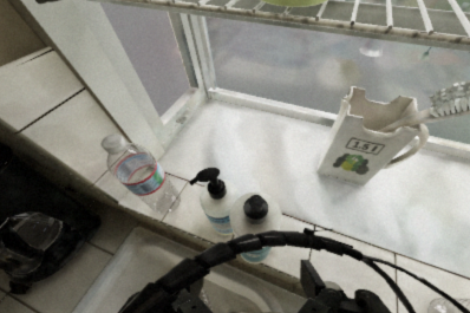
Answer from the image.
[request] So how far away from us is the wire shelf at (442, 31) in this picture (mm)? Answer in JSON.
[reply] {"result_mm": 159}
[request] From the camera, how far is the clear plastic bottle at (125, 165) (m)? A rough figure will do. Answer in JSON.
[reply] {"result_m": 0.26}
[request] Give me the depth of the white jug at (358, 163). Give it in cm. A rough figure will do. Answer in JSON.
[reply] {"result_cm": 38}
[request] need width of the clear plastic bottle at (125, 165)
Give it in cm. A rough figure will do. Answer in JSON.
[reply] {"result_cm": 7}
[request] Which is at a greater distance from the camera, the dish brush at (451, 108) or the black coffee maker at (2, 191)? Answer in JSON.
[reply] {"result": "black coffee maker"}
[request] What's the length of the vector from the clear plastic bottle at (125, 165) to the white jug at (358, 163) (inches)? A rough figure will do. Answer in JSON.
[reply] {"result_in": 17}
